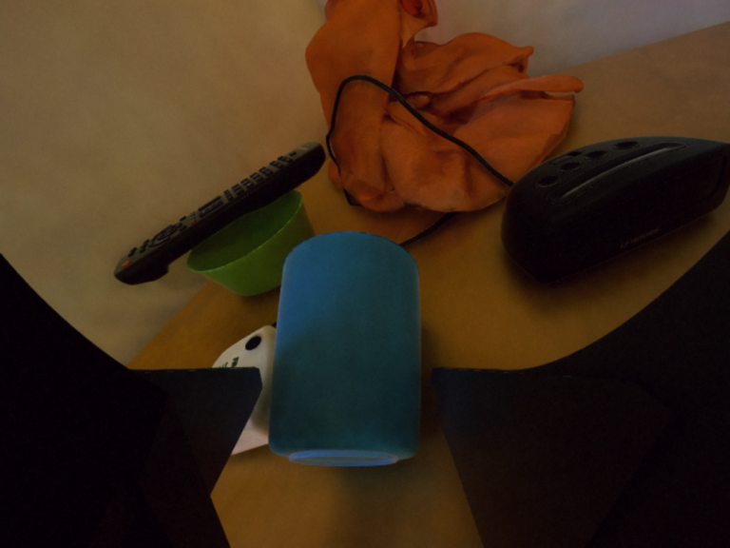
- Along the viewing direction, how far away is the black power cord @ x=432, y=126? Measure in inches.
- 8.6 inches.
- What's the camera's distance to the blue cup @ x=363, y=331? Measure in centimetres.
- 9.8 centimetres.
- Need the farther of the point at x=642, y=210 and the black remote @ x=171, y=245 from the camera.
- The black remote @ x=171, y=245.
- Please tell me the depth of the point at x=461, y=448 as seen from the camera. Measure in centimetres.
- 8.4 centimetres.
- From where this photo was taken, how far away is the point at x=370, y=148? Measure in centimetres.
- 23.5 centimetres.
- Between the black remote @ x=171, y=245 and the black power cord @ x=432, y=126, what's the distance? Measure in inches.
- 9.3 inches.
